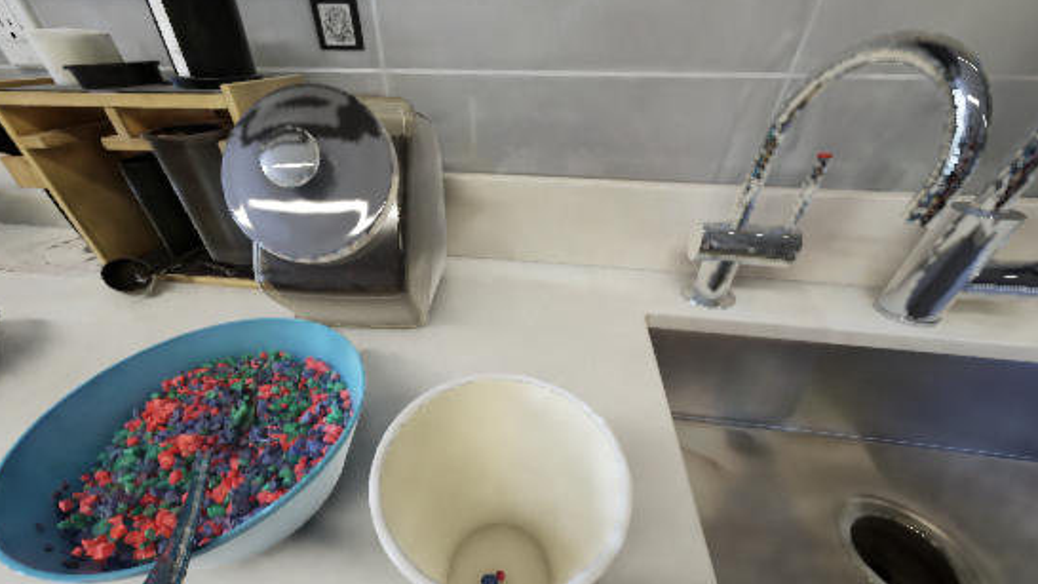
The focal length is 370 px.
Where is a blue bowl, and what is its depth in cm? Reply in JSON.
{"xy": [54, 434], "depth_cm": 20.7}
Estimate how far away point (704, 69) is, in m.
0.356
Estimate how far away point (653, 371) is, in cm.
32.7
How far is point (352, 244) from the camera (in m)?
0.269
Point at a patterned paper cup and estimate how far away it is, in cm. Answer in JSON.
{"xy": [504, 459], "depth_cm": 18.8}
